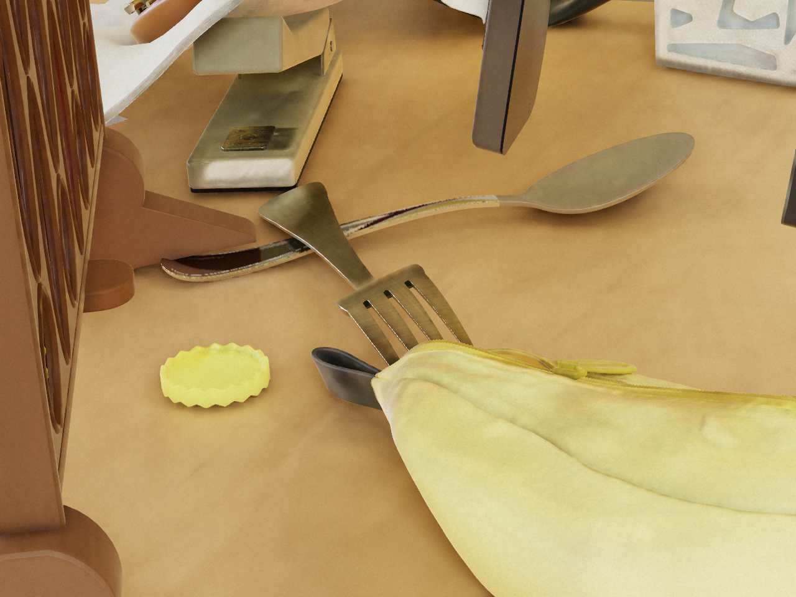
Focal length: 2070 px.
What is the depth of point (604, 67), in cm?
86.5
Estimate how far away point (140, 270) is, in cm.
69.0
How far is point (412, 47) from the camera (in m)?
0.91
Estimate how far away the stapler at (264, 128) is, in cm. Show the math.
Real size ~ 6.3 cm
Edges: (264, 16), (264, 191)
Apparent size = 191 - 16 = 175 px
Distance from the camera = focal length * real size / apparent size = 2070 * 6.3 / 175 = 74.5 cm
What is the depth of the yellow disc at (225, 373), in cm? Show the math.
Real size ~ 3.1 cm
Edges: (161, 380), (269, 369)
Apparent size = sqrt((269 - 161)**2 + (380 - 369)**2) = 109 px
Distance from the camera = focal length * real size / apparent size = 2070 * 3.1 / 109 = 58.9 cm
